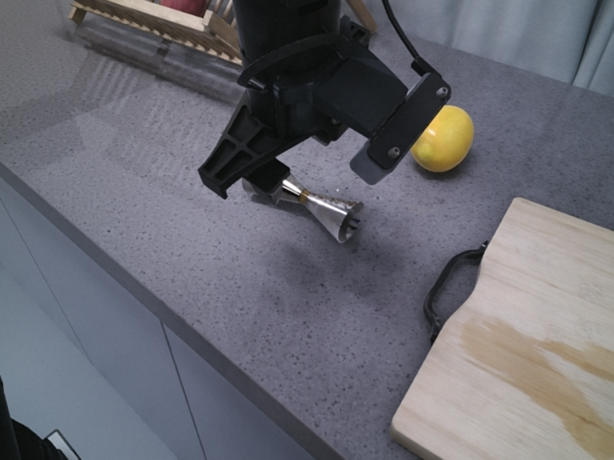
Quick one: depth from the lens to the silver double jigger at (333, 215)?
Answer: ~41.1 cm
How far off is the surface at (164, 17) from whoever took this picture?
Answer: ~54.8 cm
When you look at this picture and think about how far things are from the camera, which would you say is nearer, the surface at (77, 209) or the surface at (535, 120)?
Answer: the surface at (77, 209)
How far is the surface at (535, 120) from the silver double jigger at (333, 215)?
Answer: ~35.2 cm
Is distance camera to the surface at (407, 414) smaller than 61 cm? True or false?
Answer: true
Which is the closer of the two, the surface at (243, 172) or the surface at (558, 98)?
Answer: the surface at (243, 172)
